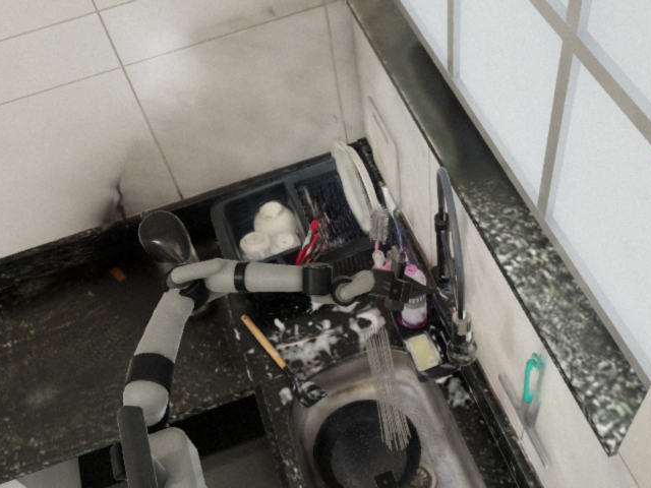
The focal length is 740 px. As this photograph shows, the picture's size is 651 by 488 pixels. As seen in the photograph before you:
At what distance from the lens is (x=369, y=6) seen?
1.78 metres

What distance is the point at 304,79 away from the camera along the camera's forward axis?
198.4cm

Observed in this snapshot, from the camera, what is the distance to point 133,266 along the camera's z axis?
2.19 m

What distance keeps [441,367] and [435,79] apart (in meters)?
0.69

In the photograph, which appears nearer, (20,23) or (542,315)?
(542,315)

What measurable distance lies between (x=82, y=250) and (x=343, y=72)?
2.997 ft

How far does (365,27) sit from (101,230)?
96.7cm

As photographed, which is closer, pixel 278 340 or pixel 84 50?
pixel 84 50

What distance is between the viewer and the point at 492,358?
162.6cm

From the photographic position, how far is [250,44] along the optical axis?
1846 millimetres

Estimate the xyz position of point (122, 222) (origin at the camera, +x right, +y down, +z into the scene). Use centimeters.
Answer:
(-58.5, -6.3, 215.7)

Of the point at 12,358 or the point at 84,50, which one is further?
the point at 12,358

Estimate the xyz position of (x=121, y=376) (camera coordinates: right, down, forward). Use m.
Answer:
(-0.540, 0.352, 1.982)

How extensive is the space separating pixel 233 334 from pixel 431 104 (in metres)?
0.85

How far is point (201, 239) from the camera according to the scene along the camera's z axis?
222.0 centimetres

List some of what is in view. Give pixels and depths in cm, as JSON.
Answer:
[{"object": "black dish drying rack", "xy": [230, 215], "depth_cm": 218.1}, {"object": "black sink caddy", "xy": [437, 341], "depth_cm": 190.9}, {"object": "spatula", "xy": [310, 392], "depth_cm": 185.3}, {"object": "bottle brush", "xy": [378, 223], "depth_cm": 187.3}]

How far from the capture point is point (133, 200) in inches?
83.75

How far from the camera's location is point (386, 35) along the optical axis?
1707 millimetres
